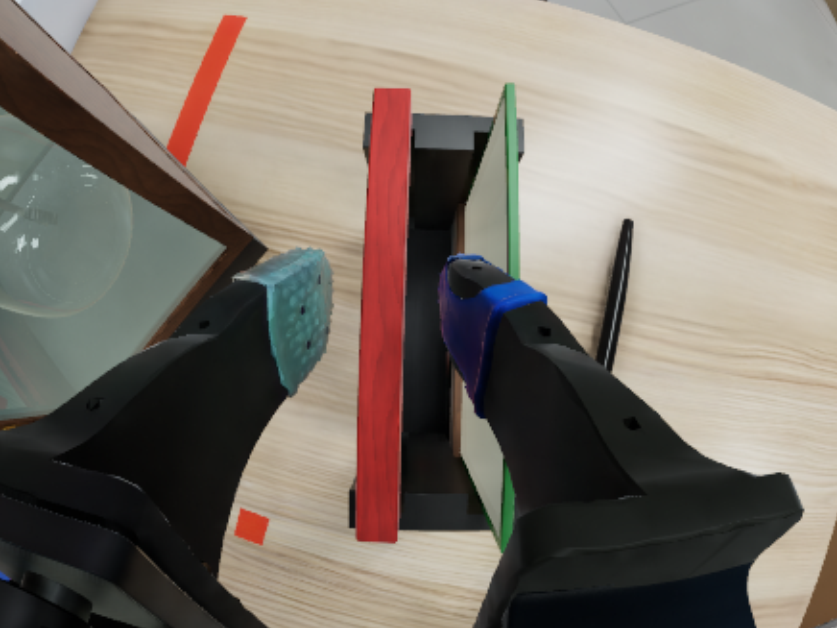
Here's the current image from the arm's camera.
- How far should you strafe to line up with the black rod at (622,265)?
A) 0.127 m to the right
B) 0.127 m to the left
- A
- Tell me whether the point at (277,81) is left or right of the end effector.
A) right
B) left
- B
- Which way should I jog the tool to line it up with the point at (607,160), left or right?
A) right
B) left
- A
